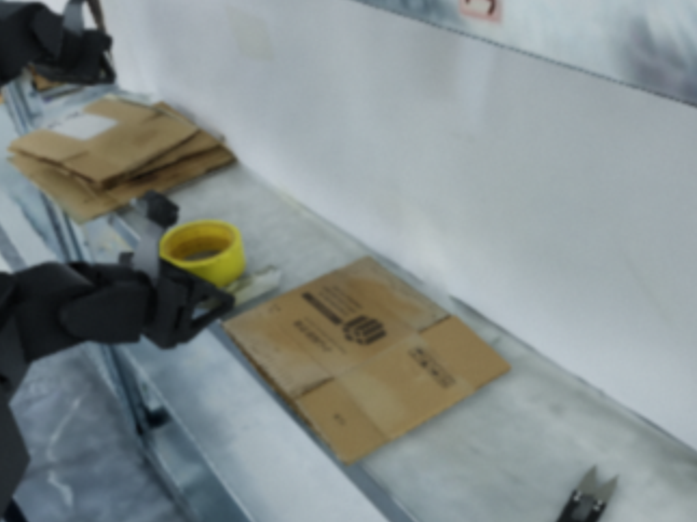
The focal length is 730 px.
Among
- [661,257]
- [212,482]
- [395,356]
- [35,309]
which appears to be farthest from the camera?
[212,482]

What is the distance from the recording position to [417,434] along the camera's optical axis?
60.7 centimetres

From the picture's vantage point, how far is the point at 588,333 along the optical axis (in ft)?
1.968

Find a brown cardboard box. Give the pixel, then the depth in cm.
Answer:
[385,372], 65.3 cm

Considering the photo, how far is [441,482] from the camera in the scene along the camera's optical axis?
56.3 cm

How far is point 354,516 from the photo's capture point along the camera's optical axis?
1.008 meters

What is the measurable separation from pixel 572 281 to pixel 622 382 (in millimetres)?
98

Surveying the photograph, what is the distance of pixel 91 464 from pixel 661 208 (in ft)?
5.130

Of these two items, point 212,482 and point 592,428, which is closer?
point 592,428

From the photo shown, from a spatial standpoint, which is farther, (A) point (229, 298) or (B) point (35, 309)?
(A) point (229, 298)

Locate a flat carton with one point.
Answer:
(130, 126)

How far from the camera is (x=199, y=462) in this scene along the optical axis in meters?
1.635

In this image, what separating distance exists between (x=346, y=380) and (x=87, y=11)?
3.274ft

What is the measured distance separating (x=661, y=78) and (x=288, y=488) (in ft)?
3.037

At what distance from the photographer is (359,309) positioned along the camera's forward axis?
72.7 cm

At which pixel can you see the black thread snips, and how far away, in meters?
[588,488], 0.541 meters

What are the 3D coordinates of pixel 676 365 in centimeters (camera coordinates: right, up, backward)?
(24.1, -7.9, -54.1)

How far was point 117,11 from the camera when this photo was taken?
1.223 metres

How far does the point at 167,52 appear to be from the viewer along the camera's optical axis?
43.31 inches

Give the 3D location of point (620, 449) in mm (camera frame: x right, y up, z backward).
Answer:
(219, -154, -580)
